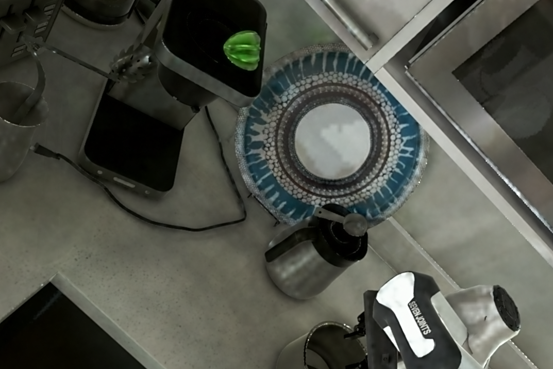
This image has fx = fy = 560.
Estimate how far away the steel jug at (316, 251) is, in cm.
116.2
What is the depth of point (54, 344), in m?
1.036
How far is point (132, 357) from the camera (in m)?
0.970
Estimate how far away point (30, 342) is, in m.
1.062
